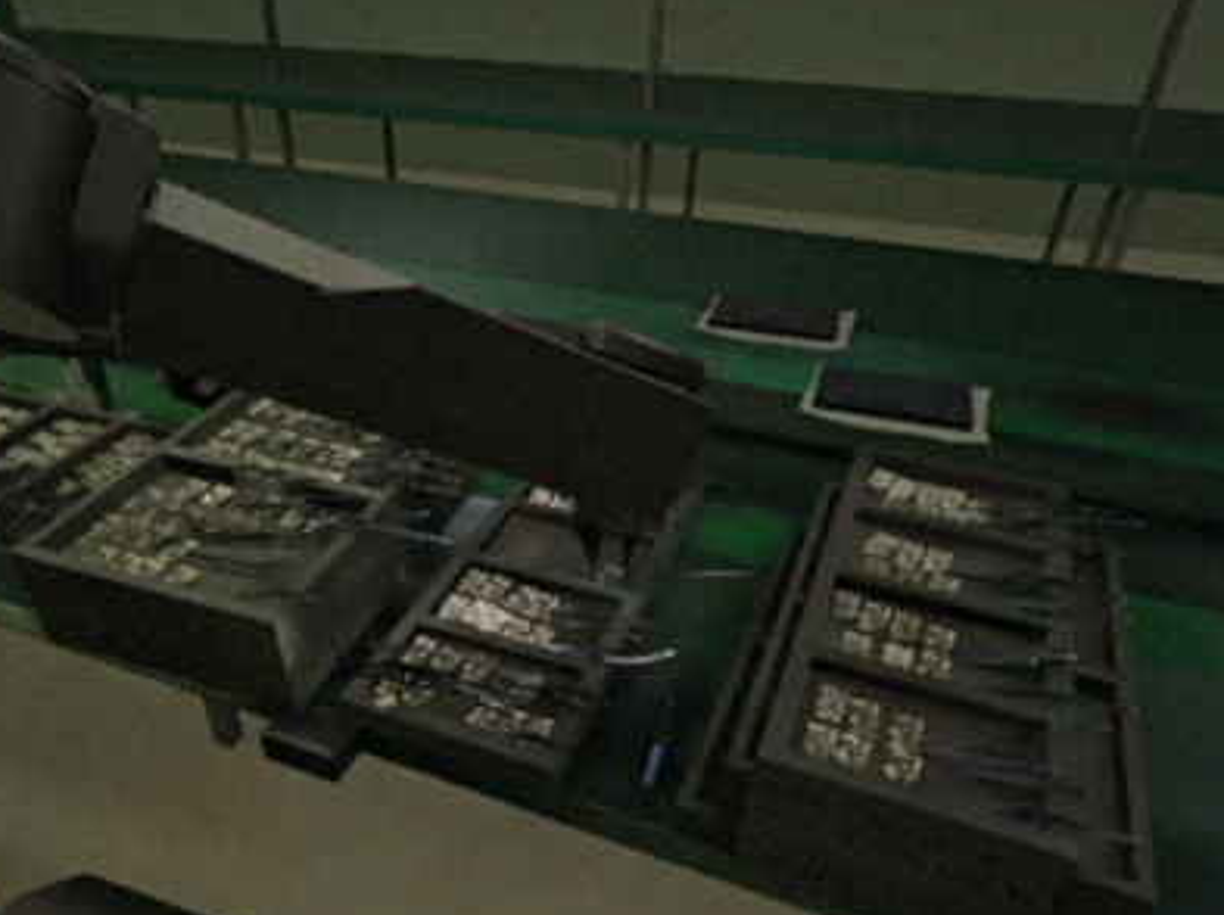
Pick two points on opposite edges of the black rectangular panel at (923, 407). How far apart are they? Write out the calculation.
Physical size ≈ 26.7 cm
Edge pixels: (810, 388), (986, 418)
Apparent size = √((986 − 810)² + (418 − 388)²) = 179 px
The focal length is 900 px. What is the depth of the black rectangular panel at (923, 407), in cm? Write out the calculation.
Distance = focal length × physical size / apparent size = 900 × 26.7 / 179 = 134.2 cm
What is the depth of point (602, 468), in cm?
53.2
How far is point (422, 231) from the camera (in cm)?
213.0
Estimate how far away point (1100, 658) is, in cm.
82.1
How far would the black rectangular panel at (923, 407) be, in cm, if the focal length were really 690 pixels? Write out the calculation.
Distance = focal length × physical size / apparent size = 690 × 26.7 / 179 = 102.9 cm
